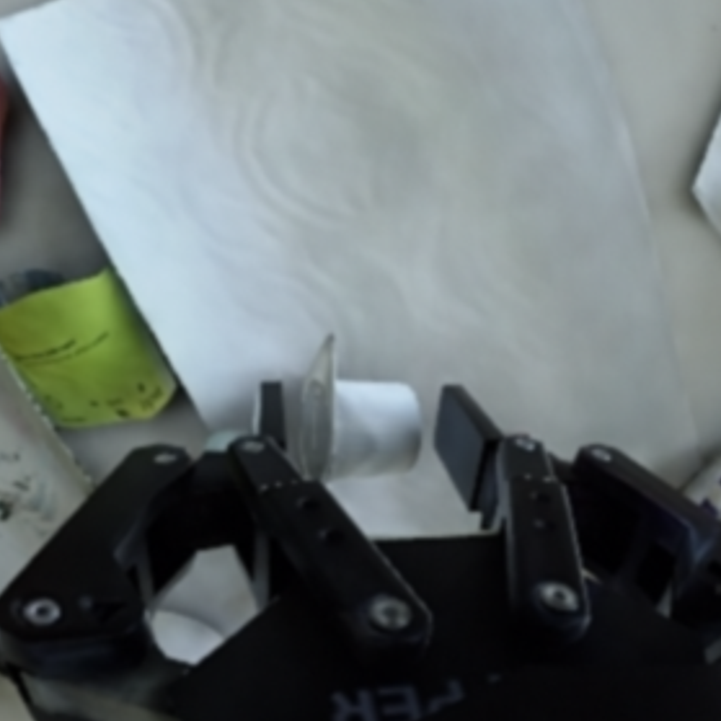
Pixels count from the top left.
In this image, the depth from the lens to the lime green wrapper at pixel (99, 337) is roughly 15.2 centimetres.
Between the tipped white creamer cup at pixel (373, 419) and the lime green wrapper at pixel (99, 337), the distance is 8.3 centimetres.
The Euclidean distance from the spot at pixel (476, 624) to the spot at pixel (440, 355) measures 12.1 centimetres.
